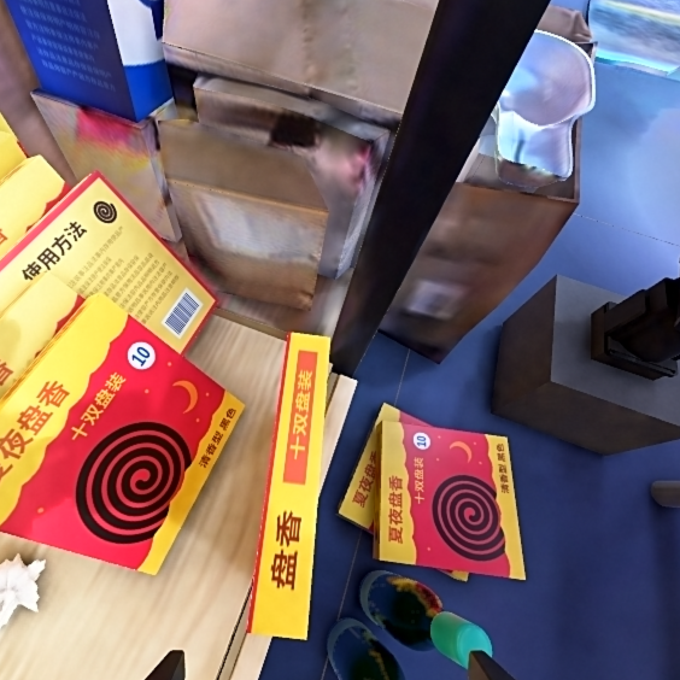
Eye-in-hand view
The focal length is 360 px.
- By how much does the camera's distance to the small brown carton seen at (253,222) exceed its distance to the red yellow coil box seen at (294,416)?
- 0.101 m behind.
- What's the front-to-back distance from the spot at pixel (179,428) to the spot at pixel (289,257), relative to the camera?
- 0.060 m, approximately.
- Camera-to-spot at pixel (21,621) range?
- It's about 0.200 m away.
